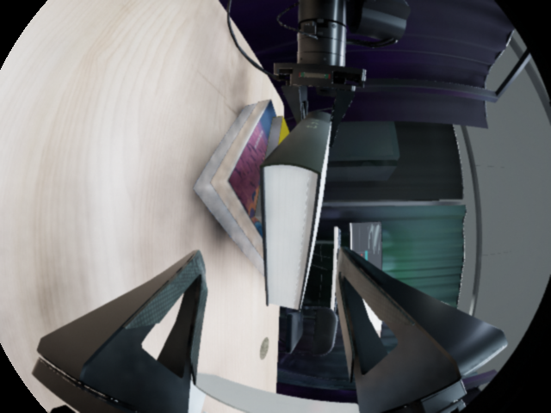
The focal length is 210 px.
Question: From the black hardcover book located at [287, 163], how far is the point at [262, 144] (cm)? Round it. Just the number.
Answer: 13

Question: Taking the point at [136, 180] as the closer one, how much farther is the point at [282, 95] (cm)? Round it. Just the number.
Answer: 129

Question: Determine whether the point at [396, 153] is positioned farther from the camera than the black hardcover book located at [287, 163].
Answer: Yes

Question: Measure the point at [396, 153] to the point at [282, 95], straight line. [cm] Round it. Just the number.
Answer: 97

Question: In this image, is the point at [322, 150] over 30 cm away from the camera?
Answer: No

Question: Which one's further back, the point at [262, 144] or the point at [386, 130]?
Answer: point at [386, 130]

Question: The point at [205, 188] is less than 11 cm from camera, true?
Answer: No

